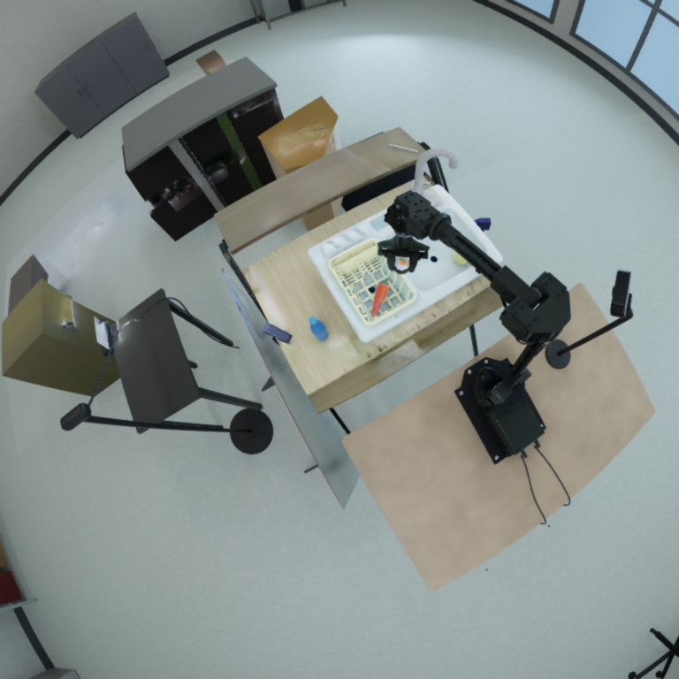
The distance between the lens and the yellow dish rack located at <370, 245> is 29.6 inches.
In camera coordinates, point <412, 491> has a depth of 27.3 inches.
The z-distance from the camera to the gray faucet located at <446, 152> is 23.2 inches.
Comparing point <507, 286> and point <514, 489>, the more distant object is point <514, 489>.
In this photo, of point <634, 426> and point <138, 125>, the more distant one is point <138, 125>.
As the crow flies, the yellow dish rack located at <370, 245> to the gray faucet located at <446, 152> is 10.8 inches.
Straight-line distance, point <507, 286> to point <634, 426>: 27.0 inches.
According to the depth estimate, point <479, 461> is 27.2 inches from the camera.
